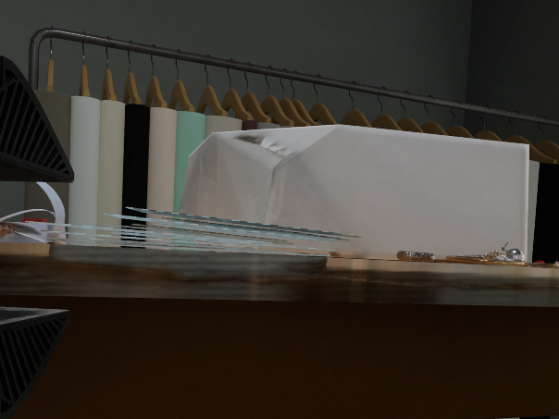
Does the point at (402, 263) appear on the left or right relative to the tool tip?
Answer: right
How much farther forward along the gripper's pointing direction is the point at (402, 263) than the fingertips (cm)? A rough figure will do. Digits only.
Answer: 13
gap between jaw tips and the point at (196, 412) (cm)? A rough figure will do. Digits only.
Answer: 19
